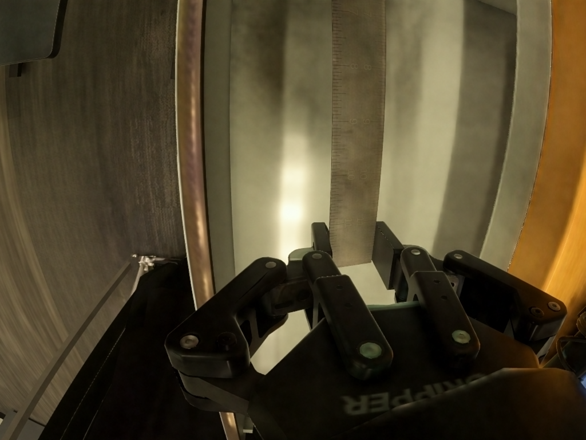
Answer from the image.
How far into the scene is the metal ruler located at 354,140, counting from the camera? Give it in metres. The depth is 0.135 m.
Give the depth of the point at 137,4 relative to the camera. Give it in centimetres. Its depth is about 81.3 cm.
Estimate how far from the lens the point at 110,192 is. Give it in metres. I'd say 1.101 m.
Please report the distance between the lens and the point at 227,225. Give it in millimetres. About 255 mm from the camera.
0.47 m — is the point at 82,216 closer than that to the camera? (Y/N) N
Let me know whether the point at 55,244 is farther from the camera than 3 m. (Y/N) N
